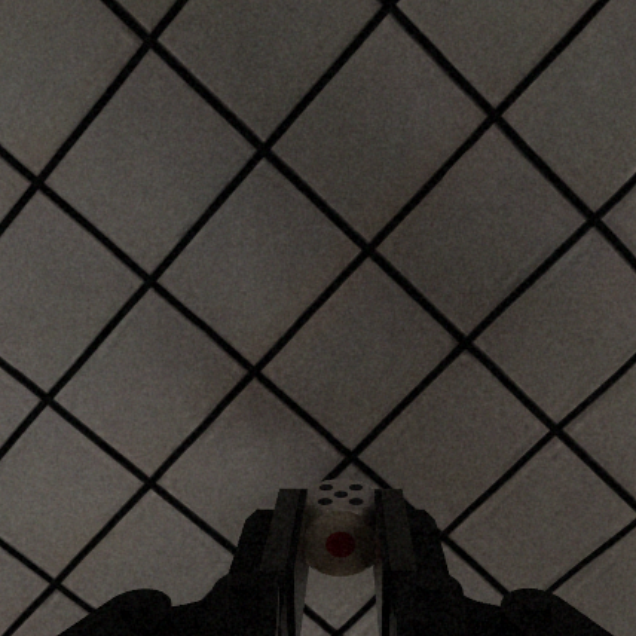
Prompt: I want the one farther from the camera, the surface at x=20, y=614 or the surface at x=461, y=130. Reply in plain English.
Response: Between the surface at x=20, y=614 and the surface at x=461, y=130, the one lying at greater depth is the surface at x=20, y=614.

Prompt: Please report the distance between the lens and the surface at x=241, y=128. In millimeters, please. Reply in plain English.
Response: The z-distance from the camera to the surface at x=241, y=128 is 186 mm.

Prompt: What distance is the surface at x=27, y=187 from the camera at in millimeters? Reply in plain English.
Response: The distance from the camera to the surface at x=27, y=187 is 191 mm.

